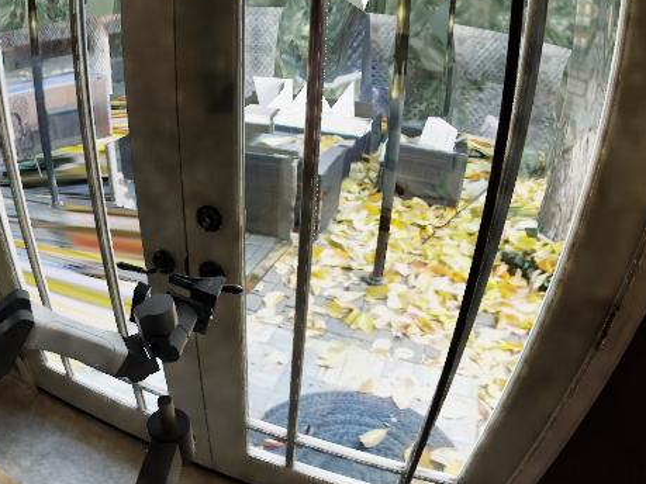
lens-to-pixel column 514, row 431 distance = 968 millimetres
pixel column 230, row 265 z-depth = 990 millimetres
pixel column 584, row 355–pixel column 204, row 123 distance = 903 millimetres
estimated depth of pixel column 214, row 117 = 837 millimetres
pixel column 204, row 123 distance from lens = 848 millimetres
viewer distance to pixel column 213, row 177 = 900 millimetres
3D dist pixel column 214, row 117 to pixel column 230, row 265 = 330 millimetres
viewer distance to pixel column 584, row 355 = 825 millimetres
